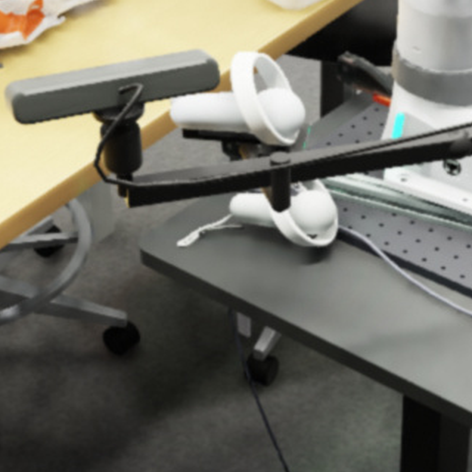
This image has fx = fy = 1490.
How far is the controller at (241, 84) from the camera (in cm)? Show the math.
Actual size ≈ 7.5 cm
Edge pixels: (233, 131), (248, 51)
Size in pixels = sqrt((248 - 233)^2 + (131 - 51)^2) = 81 px
Depth = focal length * actual size / size in pixels = 1490 * 7.5 / 81 = 138.0 cm
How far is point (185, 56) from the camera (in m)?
1.245
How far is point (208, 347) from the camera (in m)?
2.902
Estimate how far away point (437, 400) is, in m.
1.494
